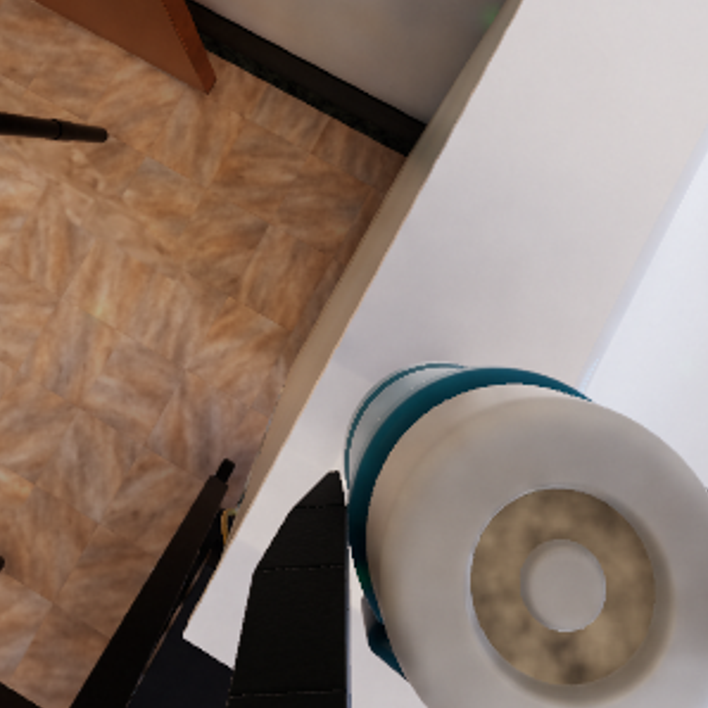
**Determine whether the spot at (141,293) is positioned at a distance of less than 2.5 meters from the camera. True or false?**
True.

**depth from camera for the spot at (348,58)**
I'd estimate 0.810 meters.

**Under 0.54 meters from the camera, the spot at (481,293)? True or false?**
True.

